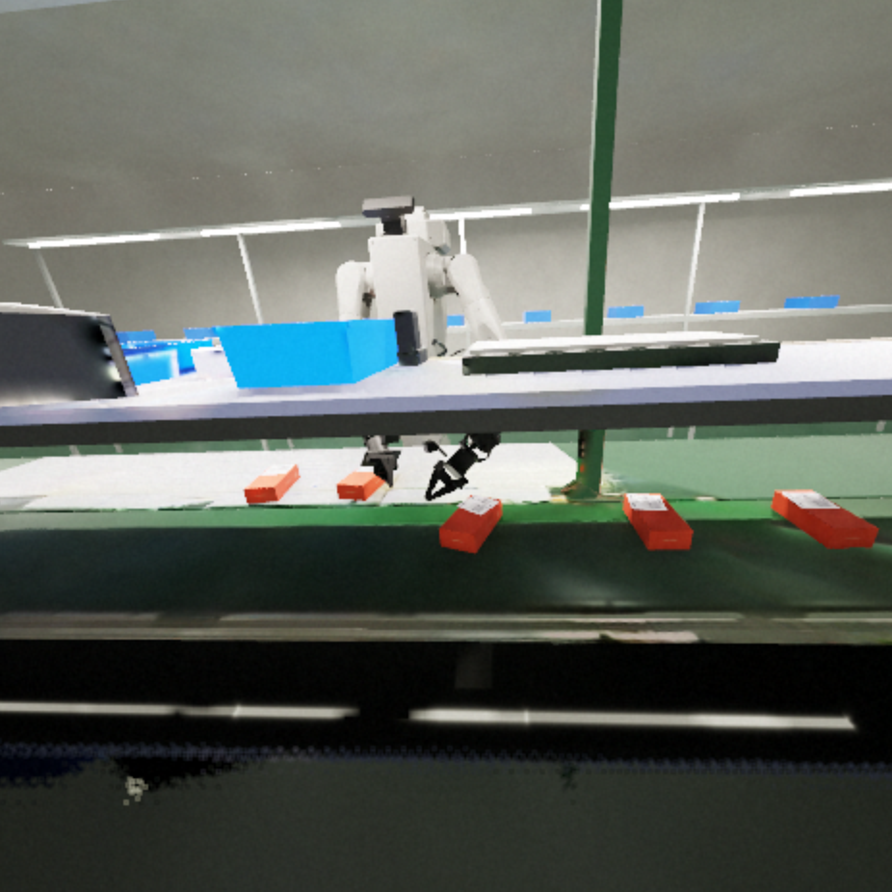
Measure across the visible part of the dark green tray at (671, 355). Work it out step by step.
Physical size ≈ 53.6 cm
Edge pixels: (460, 359), (778, 355)
Size in the image = √((778 − 460)² + (359 − 355)²) = 318 px
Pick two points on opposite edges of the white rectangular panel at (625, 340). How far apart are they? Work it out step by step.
Physical size ≈ 50.1 cm
Edge pixels: (472, 348), (756, 335)
Size in the image = √((756 − 472)² + (348 − 335)²) = 284 px
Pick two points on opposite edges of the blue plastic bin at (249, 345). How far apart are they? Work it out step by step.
Physical size ≈ 10.3 cm
Edge pixels: (304, 321), (306, 384)
Size in the image = √((306 − 304)² + (384 − 321)²) = 63 px
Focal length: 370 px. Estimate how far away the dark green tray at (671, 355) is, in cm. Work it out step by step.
Distance = focal length × physical size ÷ size in the image = 370 × 53.6 ÷ 318 = 62.4 cm
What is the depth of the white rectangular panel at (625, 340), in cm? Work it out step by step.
Distance = focal length × physical size ÷ size in the image = 370 × 50.1 ÷ 284 = 65.3 cm
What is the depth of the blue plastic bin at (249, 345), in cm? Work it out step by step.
Distance = focal length × physical size ÷ size in the image = 370 × 10.3 ÷ 63 = 60.5 cm
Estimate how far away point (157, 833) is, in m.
0.394
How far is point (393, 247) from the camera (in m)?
1.265
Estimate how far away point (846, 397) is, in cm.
48.5
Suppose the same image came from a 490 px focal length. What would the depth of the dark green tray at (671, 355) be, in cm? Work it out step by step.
Distance = focal length × physical size ÷ size in the image = 490 × 53.6 ÷ 318 = 82.6 cm
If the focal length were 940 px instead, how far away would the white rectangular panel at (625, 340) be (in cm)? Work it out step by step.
Distance = focal length × physical size ÷ size in the image = 940 × 50.1 ÷ 284 = 165.8 cm
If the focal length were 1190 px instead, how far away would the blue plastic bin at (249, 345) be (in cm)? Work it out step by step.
Distance = focal length × physical size ÷ size in the image = 1190 × 10.3 ÷ 63 = 194.6 cm
